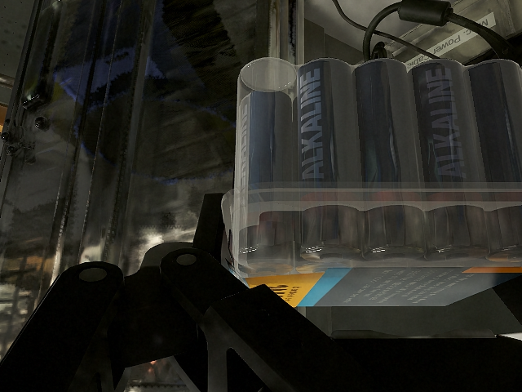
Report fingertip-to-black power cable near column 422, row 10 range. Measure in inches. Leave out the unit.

9.9

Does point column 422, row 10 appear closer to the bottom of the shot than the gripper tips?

no

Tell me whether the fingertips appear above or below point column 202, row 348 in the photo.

above

